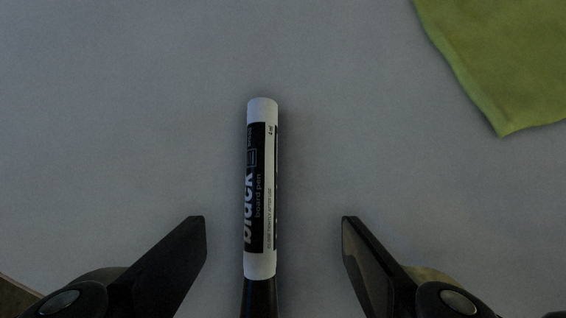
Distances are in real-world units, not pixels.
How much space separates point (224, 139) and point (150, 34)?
0.09 metres

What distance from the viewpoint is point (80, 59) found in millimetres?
120

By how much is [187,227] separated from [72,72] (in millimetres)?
140

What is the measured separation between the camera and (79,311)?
0.03m

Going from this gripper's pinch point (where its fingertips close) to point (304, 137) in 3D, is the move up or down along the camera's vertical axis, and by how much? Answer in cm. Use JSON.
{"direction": "up", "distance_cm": 4.7}

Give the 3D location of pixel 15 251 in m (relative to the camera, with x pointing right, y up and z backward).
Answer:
(-0.144, -0.050, -0.098)

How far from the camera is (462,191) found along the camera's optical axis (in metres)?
0.11

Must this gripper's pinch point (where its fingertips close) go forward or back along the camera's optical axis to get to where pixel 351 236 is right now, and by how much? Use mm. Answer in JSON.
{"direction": "back", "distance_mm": 17}

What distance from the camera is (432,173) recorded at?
10.8cm

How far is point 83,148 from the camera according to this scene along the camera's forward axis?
0.11 m

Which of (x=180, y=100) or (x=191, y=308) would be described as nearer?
(x=191, y=308)

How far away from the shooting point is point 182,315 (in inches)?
3.66

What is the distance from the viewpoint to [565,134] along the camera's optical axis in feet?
0.38

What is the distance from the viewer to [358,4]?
0.430 feet

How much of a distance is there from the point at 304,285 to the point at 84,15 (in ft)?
0.74

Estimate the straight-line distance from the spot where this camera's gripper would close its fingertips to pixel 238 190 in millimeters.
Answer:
34

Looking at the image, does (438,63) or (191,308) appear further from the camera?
(438,63)

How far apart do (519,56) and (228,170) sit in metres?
0.20

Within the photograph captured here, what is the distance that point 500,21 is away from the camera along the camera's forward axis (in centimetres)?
12.5

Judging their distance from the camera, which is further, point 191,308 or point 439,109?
point 439,109

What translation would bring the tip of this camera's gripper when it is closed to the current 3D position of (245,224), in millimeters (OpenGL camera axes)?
(-14, 2, -4)

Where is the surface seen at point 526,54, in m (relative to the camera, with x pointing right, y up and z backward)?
(0.161, 0.069, -0.120)

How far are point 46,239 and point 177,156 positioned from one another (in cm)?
8.1

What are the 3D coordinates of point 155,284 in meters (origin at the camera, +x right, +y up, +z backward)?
(-0.034, -0.034, -0.049)

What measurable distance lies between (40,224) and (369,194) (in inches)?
7.30
